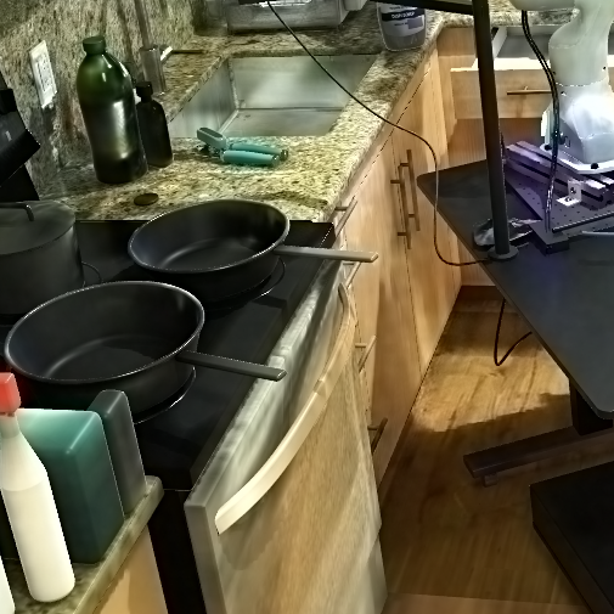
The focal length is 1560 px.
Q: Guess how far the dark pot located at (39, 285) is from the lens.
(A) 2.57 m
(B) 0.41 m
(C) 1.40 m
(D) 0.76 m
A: (A) 2.57 m
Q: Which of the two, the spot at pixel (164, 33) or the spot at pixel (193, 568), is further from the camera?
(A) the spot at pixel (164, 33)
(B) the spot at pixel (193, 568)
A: (A) the spot at pixel (164, 33)
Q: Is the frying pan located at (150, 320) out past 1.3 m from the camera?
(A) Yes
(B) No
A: (A) Yes
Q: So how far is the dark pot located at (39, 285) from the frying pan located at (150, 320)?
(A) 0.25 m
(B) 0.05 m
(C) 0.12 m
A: (A) 0.25 m
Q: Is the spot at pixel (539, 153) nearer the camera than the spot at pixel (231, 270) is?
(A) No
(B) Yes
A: (A) No
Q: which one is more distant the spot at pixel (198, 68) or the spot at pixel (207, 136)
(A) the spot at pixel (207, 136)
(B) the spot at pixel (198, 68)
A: (B) the spot at pixel (198, 68)
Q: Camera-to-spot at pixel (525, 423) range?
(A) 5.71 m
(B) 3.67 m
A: (B) 3.67 m
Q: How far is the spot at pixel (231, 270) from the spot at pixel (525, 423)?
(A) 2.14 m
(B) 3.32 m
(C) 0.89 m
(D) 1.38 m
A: (D) 1.38 m
